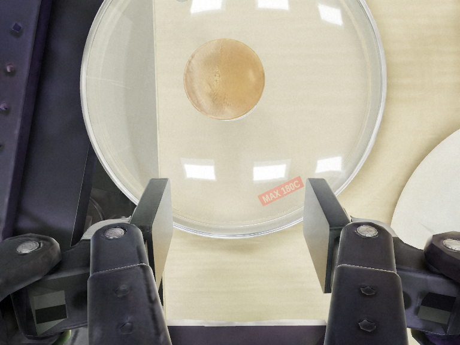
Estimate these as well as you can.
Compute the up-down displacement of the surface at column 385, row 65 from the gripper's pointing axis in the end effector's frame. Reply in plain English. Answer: 0.038 m up relative to the gripper axis.
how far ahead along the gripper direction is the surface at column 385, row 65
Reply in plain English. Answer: Approx. 0.089 m.
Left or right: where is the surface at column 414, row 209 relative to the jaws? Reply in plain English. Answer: Right!
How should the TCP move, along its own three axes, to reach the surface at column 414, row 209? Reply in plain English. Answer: Move the gripper 0.090 m right, 0.029 m down and 0.051 m forward.
